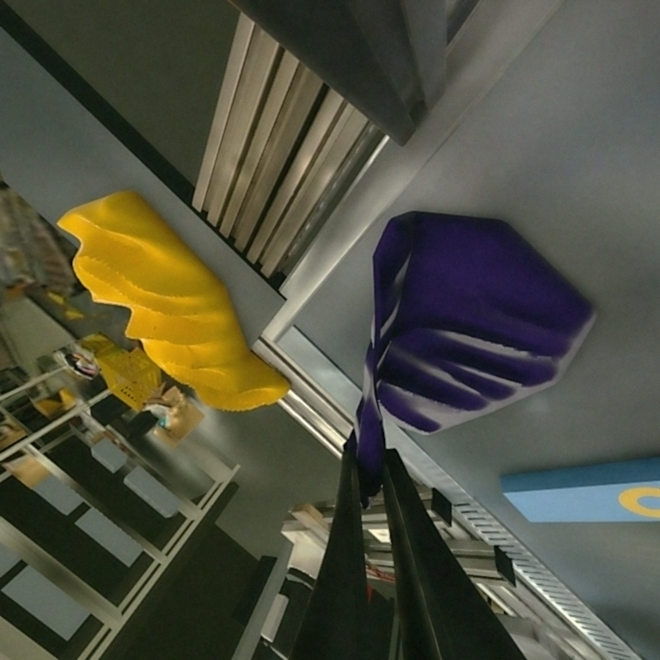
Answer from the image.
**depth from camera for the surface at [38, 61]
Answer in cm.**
Close to 21 cm.

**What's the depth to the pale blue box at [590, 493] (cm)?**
Estimated at 18 cm.

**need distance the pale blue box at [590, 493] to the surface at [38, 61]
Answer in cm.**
It's about 58 cm.

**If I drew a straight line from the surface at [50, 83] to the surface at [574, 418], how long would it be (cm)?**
Around 51 cm.

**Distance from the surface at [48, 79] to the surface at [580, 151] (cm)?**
About 40 cm, straight-line.

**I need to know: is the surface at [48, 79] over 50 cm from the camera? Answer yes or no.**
No.

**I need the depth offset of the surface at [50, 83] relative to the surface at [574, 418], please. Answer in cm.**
The gap is 3 cm.

